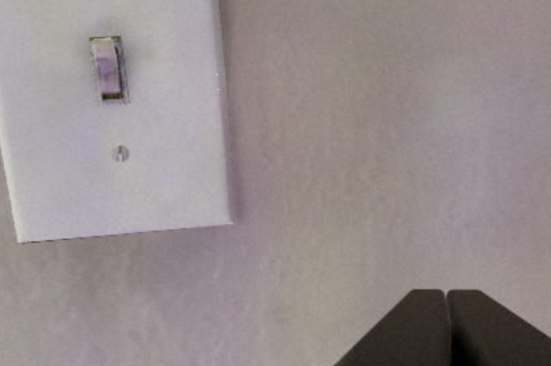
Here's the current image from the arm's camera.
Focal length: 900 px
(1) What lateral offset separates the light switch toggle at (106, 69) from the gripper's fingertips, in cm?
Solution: Left 10.5 cm.
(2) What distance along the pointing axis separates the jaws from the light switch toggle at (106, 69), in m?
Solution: 0.211 m.
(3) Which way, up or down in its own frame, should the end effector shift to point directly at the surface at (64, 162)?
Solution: Down.
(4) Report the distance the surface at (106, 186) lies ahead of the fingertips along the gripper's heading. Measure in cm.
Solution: 21.4 cm.
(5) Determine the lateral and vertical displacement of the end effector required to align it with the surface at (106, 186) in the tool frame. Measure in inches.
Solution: Left 4.4 in and down 2.2 in.
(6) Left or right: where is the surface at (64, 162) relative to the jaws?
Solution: Left.
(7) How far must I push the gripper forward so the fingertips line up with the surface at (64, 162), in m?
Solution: 0.211 m.
